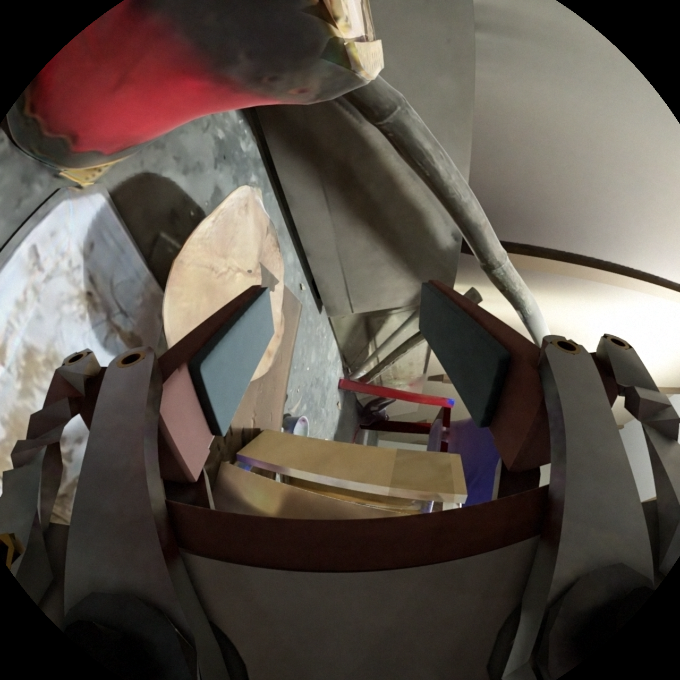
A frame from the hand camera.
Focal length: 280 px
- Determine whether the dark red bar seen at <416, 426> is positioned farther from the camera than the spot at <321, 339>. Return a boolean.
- true
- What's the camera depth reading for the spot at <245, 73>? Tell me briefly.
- Depth: 7.8 cm.
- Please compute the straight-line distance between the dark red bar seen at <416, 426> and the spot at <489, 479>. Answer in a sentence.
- My estimate is 69.8 cm.
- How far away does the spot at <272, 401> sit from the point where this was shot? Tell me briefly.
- 32.6 cm.
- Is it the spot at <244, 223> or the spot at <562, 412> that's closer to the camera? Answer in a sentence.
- The closer one is the spot at <562, 412>.
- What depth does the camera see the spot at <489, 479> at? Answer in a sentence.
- Its depth is about 71.1 cm.
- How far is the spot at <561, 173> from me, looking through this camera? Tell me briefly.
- 40.6 cm.
